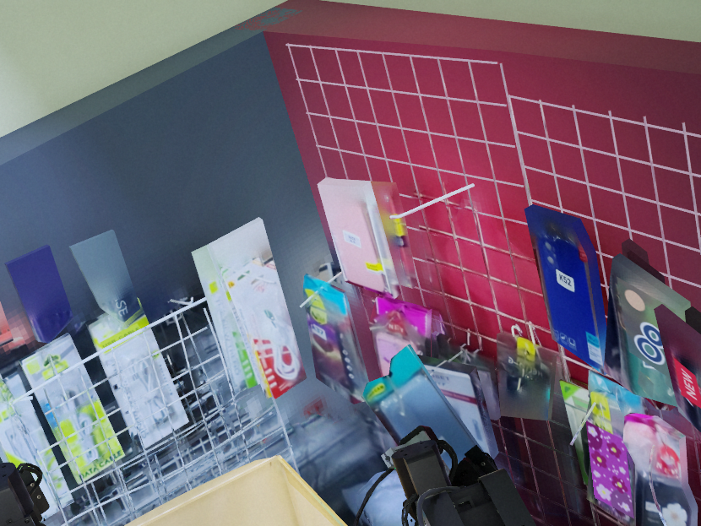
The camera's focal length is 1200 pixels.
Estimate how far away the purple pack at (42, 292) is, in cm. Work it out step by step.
Real size ≈ 12.2 cm
Edge pixels: (26, 253), (59, 332)
Size in the image = √((59 − 26)² + (332 − 253)²) = 86 px
Depth = focal length × real size ÷ size in the image = 1200 × 12.2 ÷ 86 = 170.2 cm
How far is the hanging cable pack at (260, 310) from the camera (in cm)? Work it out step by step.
Real size ≈ 7.4 cm
Edge pixels: (239, 319), (285, 300)
Size in the image = √((285 − 239)² + (319 − 300)²) = 50 px
Depth = focal length × real size ÷ size in the image = 1200 × 7.4 ÷ 50 = 177.6 cm
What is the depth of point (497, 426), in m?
1.84
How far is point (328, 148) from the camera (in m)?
1.83
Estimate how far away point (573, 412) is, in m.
1.64
